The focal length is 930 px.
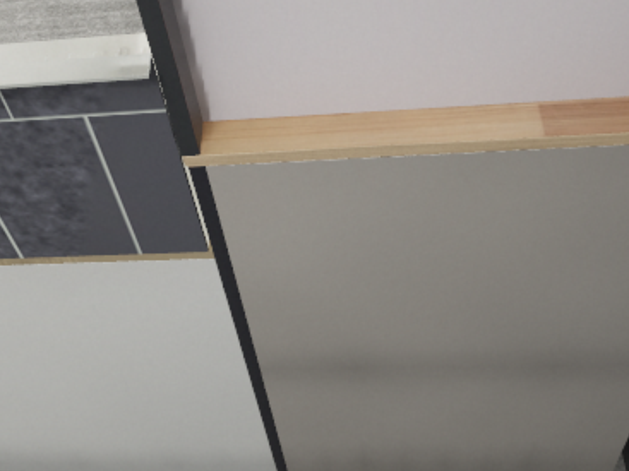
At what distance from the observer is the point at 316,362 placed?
0.878 m

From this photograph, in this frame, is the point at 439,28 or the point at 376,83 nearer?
the point at 439,28

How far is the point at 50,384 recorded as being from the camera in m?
0.928

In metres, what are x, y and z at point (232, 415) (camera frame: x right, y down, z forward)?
(-0.086, 0.184, 0.982)

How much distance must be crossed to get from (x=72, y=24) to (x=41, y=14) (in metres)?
0.072

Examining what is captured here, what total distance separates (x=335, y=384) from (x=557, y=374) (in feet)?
0.657

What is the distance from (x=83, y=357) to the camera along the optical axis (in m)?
0.876

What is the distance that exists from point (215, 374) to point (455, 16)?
0.468 meters

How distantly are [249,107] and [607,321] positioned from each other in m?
0.367

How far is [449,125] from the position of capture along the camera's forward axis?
62.0 cm

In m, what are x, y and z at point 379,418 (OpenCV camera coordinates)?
(0.063, 0.183, 0.981)

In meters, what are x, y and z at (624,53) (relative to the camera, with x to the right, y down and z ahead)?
(0.188, -0.112, 0.589)

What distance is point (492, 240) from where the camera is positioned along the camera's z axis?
70.8 centimetres

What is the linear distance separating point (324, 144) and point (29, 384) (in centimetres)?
47.6

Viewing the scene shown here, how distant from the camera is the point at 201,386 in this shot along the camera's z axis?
0.925 m

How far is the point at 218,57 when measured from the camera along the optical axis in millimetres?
585

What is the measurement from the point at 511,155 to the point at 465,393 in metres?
0.363

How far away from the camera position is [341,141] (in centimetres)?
61.9

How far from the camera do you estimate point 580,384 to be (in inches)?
35.72
